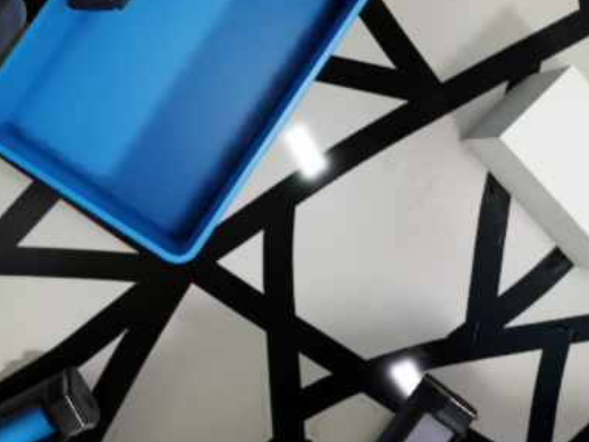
### Estimate the camera's range to point [508, 404]. Use centimeters. Roughly is fine. Number only.
58

### In this picture, how far from the camera is the white box at [562, 148]? Use centimeters. Roughly is fine. Number only.
50

### Point [211, 171] is less than 36 cm from camera, true? Yes or no?
No.

### How far is point [486, 0] from me, looking through this camera? Use centimeters. Roughly is fine. Number only.
56

### Depth estimate for point [506, 107], please. Use centimeters. Roughly is fine. Number only.
54

### What's the distance to point [234, 116] from the camera position? Use centimeters. Roughly is fine. Number only.
54

### Point [274, 194] — depth? Use centimeters. Roughly is fine. Number only.
55

